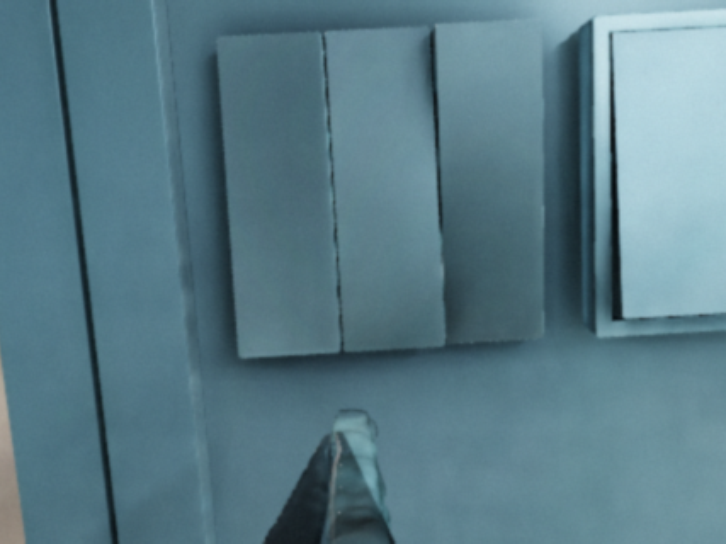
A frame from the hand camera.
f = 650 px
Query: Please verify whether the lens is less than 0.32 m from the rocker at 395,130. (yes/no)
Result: Yes.
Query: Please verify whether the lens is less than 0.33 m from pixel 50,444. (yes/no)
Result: Yes.
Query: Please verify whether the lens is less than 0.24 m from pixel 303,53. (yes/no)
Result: Yes.
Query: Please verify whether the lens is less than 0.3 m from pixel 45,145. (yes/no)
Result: Yes.
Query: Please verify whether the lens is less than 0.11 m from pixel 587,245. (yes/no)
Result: No.
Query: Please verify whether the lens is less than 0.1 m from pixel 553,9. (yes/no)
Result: No.
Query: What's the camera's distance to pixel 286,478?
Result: Approx. 0.196 m.
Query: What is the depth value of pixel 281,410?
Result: Approx. 0.193 m.
